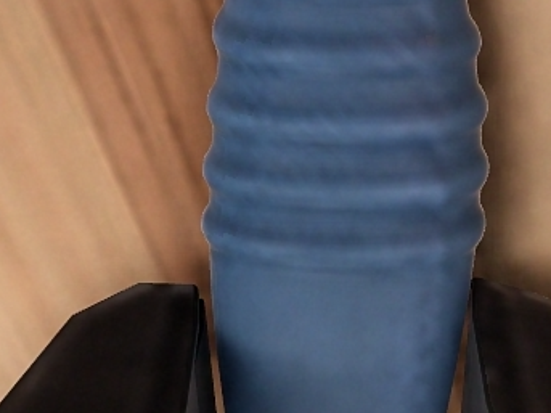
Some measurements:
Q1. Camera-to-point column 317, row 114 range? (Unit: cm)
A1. 7 centimeters

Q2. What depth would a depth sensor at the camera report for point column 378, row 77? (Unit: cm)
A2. 7 centimeters

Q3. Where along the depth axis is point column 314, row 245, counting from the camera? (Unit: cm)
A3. 7 centimeters

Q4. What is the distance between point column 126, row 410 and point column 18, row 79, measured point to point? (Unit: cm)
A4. 3 centimeters

